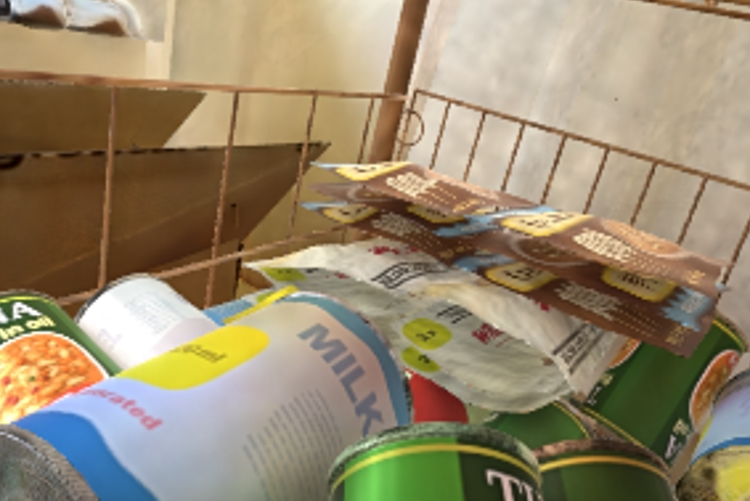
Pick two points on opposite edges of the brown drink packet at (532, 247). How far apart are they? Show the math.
Actual size ~ 21.2 cm
Opposite edges: (349, 182), (714, 312)
Size in pixels = sqrt((714 - 349)**2 + (312 - 182)**2) = 387 px
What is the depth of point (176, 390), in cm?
12.9
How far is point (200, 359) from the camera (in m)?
0.143
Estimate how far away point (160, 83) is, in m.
0.244
